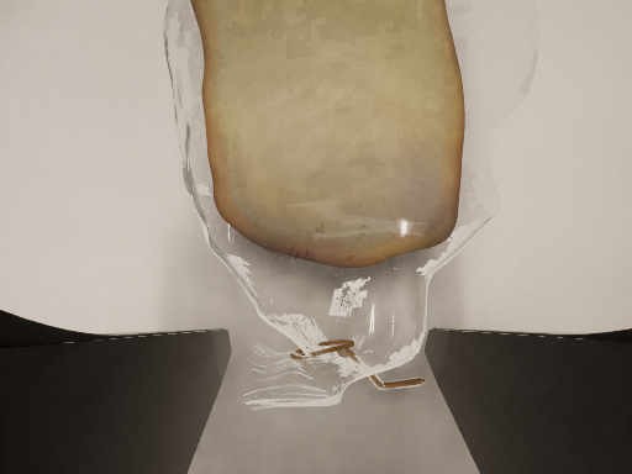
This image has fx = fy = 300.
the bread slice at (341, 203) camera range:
4.2 inches
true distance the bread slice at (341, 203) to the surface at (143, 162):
4.0 inches
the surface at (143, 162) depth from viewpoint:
5.8 inches
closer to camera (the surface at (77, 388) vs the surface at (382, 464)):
the surface at (77, 388)
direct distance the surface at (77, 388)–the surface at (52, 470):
0.4 inches
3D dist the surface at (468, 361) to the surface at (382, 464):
2.9 inches
